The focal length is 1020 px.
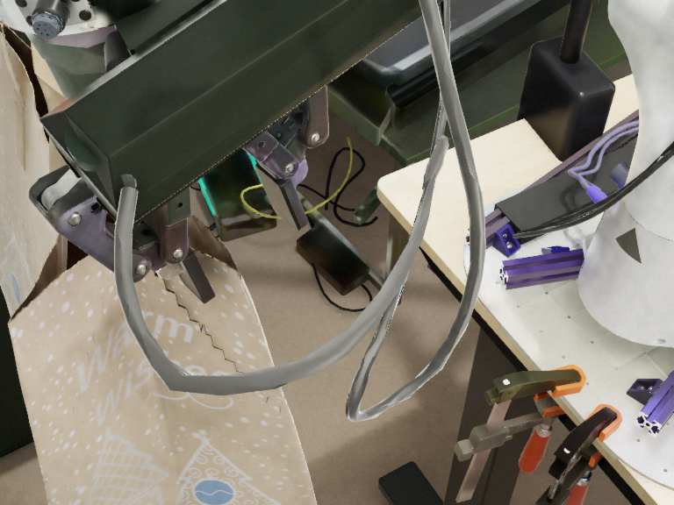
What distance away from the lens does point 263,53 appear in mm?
312

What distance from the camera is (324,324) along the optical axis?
7.263 feet

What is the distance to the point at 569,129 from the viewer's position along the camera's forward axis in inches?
50.84

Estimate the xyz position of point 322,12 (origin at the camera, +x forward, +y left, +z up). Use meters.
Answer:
(0.319, 0.005, 0.075)

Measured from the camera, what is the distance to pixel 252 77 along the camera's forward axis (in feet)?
1.024

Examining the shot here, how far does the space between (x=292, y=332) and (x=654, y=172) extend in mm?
1361

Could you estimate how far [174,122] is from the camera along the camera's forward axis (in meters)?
0.303

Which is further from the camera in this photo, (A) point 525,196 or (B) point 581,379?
(A) point 525,196

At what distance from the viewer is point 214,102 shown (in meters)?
0.308

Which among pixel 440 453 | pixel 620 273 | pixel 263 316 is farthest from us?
pixel 263 316

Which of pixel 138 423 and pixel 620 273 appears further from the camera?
pixel 620 273

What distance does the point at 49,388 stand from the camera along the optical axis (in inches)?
20.36

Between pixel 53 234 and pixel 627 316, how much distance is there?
26.06 inches

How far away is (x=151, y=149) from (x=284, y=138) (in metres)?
0.174

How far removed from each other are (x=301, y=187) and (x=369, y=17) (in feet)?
7.122

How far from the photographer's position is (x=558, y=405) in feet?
3.659

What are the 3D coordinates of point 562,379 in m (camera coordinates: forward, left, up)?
(1.071, -0.235, -0.133)

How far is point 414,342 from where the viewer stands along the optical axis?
7.178 ft

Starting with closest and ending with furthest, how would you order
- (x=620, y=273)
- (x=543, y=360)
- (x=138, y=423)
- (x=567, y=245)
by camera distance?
(x=138, y=423) < (x=620, y=273) < (x=543, y=360) < (x=567, y=245)

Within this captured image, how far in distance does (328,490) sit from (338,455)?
0.079m

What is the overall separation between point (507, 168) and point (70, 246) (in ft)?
2.230

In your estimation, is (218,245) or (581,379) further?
(581,379)

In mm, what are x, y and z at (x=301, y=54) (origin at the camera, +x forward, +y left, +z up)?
(318, 11, 62)
